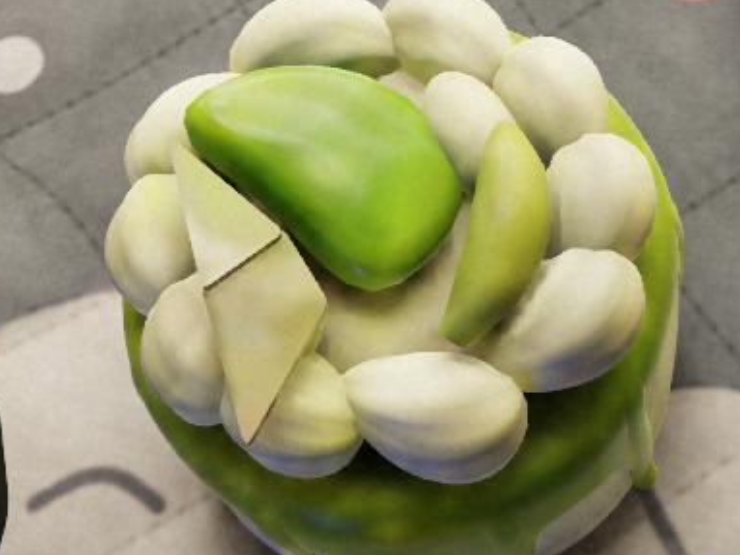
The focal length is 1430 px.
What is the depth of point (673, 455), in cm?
18.4
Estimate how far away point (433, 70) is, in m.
0.158
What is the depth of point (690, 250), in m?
0.196
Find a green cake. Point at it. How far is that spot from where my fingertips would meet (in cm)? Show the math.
Where the fingertips would meet: pixel (556, 467), depth ≈ 11.2 cm
Green cake: pixel (370, 401), depth ≈ 14.1 cm
Forward = object depth - fingertip depth = 14.1 - 11.2 = 2.9 cm
Right of the fingertips ≈ -1.5 cm
Down from the fingertips ≈ 0.0 cm
Total distance = √(forward² + right² + down²) = √(2.9² + (-1.5)² + 0.0²) = 3.3 cm
